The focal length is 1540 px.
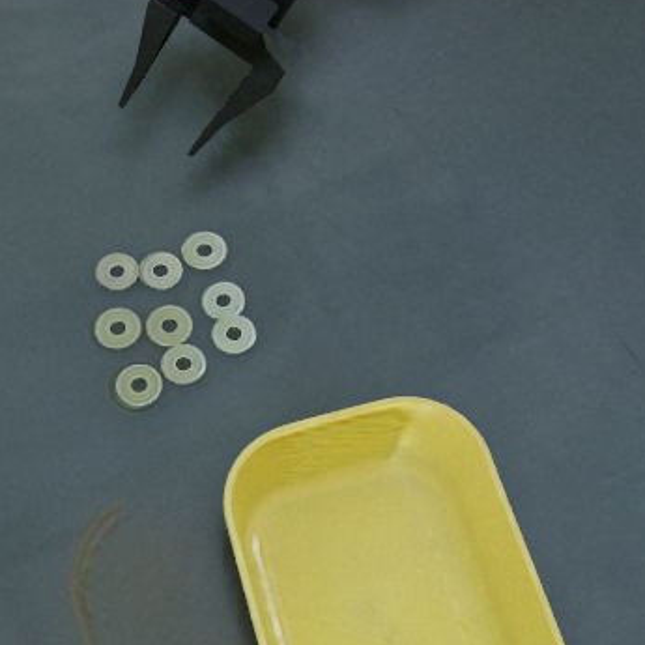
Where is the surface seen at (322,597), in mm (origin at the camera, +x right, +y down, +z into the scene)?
(-1, 168, 968)

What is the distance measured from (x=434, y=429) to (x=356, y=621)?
0.415 ft

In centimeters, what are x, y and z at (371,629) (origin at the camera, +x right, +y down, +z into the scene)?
(2.9, 18.5, 95.9)

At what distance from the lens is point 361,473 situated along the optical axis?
1008mm

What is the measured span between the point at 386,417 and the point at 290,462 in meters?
0.067

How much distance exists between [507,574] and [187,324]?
276 mm

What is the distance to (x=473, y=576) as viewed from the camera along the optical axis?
978mm

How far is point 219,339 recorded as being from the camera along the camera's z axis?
1.055 metres

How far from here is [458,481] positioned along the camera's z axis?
38.98 inches

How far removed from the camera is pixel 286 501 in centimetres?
99.8

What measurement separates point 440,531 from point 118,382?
0.233 metres

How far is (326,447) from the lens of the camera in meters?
0.981

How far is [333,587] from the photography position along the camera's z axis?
0.971 meters

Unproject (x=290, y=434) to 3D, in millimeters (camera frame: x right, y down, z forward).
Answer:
(-20, 68, 956)

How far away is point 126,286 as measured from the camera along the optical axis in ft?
3.520

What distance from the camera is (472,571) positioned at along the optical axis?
38.57 inches

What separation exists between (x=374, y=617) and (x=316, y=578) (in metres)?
0.042
